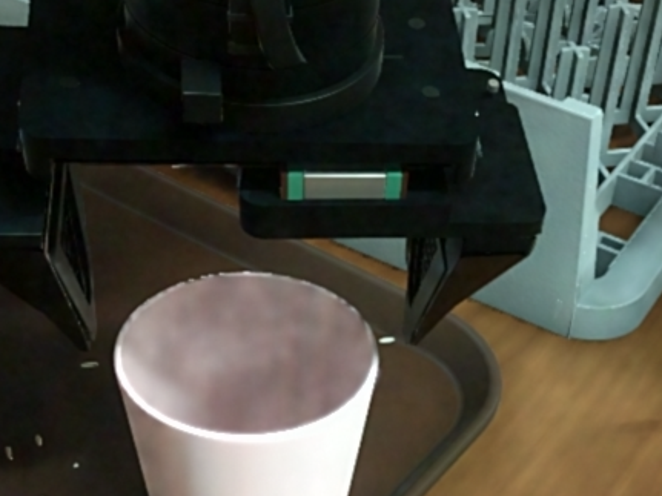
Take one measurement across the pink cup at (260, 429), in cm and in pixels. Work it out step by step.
Physical size ~ 7.0 cm
Edge pixels: (139, 462), (368, 401)
Size in the image = sqrt((368 - 139)**2 + (462 - 401)**2) = 237 px
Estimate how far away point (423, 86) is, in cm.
30.3
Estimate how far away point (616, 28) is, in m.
0.575
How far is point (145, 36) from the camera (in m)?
0.274
